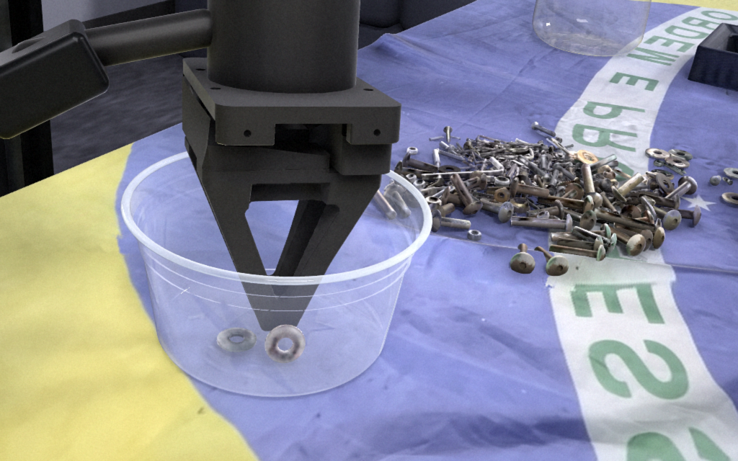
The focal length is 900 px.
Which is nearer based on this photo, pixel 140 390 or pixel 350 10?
pixel 350 10

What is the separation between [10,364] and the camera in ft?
1.166

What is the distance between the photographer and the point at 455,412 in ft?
1.165

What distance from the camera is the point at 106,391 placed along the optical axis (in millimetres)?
346

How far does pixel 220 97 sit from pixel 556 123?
405 millimetres

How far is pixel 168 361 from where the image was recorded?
36.6cm

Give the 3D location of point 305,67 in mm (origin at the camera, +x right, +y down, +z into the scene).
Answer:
(-23, -58, 319)

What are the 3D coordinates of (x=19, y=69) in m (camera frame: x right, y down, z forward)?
(-0.116, -0.053, 0.298)

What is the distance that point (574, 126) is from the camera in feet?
2.169

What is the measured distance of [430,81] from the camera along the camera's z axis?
0.724 m

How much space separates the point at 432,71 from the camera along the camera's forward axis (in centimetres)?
74.6

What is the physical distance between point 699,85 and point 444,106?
0.259 metres

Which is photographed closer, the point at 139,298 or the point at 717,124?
the point at 139,298

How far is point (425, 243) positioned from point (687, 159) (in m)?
0.249

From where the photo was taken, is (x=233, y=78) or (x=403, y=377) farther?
(x=403, y=377)

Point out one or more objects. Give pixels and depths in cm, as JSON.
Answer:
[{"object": "bolt", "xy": [686, 184], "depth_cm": 56.1}]

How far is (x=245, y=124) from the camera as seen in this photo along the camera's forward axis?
29.6 centimetres

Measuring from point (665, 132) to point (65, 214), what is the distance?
1.416ft
